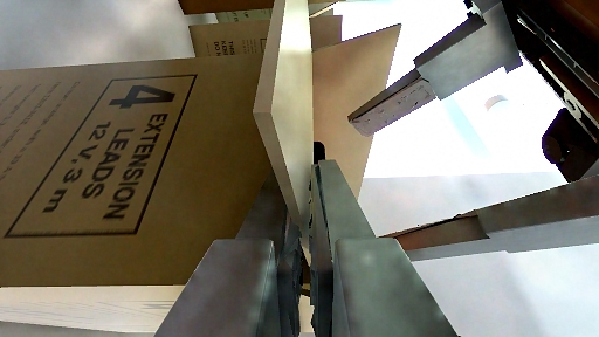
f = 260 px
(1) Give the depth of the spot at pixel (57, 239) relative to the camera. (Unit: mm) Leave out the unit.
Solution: 81
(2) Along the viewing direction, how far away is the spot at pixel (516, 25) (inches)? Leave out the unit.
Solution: 4.5
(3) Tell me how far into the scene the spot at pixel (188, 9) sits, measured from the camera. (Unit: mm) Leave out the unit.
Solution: 403
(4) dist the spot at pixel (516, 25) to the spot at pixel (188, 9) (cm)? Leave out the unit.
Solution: 43.6
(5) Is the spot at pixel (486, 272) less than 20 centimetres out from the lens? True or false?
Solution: false
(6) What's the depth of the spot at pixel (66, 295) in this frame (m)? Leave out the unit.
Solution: 0.084
